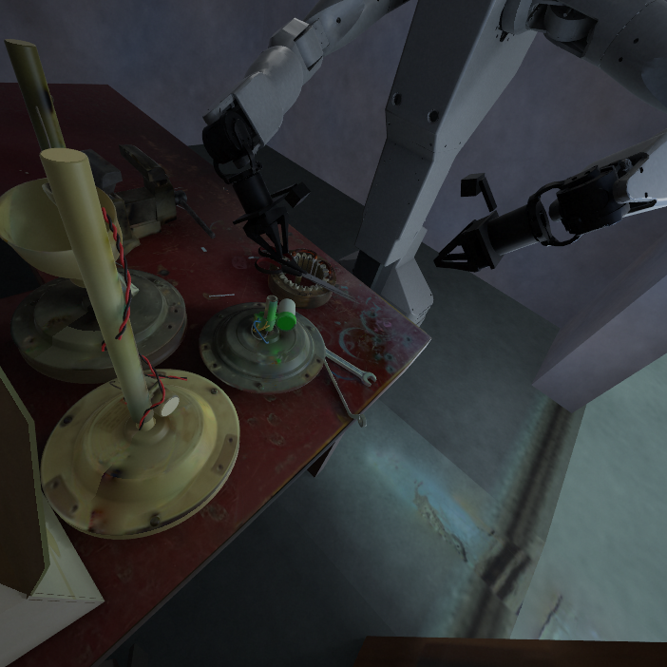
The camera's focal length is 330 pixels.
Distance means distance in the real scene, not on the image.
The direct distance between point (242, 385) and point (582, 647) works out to 51.8 cm.
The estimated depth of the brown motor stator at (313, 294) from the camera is 66.5 cm.
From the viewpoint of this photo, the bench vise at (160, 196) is 69.7 cm away.
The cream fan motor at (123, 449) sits 34.9 cm from the camera.
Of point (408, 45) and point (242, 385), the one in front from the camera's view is point (242, 385).
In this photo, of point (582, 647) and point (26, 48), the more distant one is point (582, 647).
